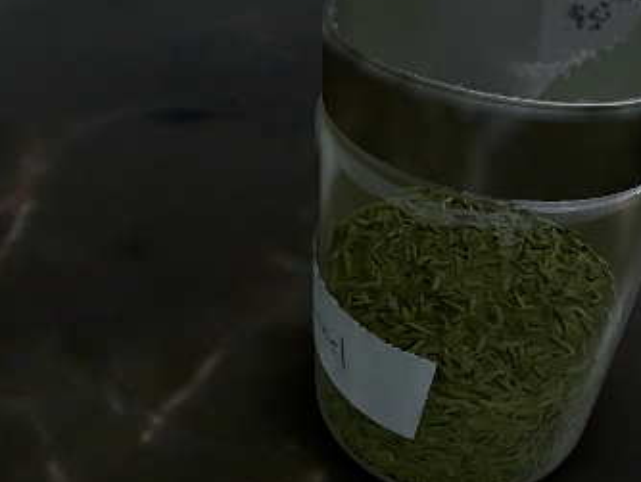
Between pixel column 597, row 409 and the clear jar at column 428, row 337, which is at greater depth? Answer in a sentence.
=> In terms of distance to the camera, between pixel column 597, row 409 and the clear jar at column 428, row 337 the larger belongs to pixel column 597, row 409.
Report the depth value at pixel column 384, row 100. Answer in a sentence.
=> Pixel column 384, row 100 sits 11.9 centimeters from the camera.
Need depth of pixel column 609, row 463 from the camera. Answer in a sentence.
=> In camera coordinates, pixel column 609, row 463 has a depth of 18.5 centimeters.
i need the depth for pixel column 183, row 112
Answer in a sentence.
=> As far as I can tell, pixel column 183, row 112 is 33.7 centimeters from the camera.
If I'm looking through this camera, how far away is pixel column 131, row 444? Answer in a sentence.
=> In camera coordinates, pixel column 131, row 444 has a depth of 19.1 centimeters.
Which one is more in the foreground, pixel column 131, row 467 or pixel column 206, row 340? Answer in a sentence.
=> Depth-wise, of pixel column 131, row 467 and pixel column 206, row 340, the nearer is pixel column 131, row 467.
How far off is the clear jar at column 428, row 337 from pixel column 131, row 467? Answer in a sentence.
=> distance from pixel column 131, row 467 to the clear jar at column 428, row 337 is roughly 9.5 centimeters
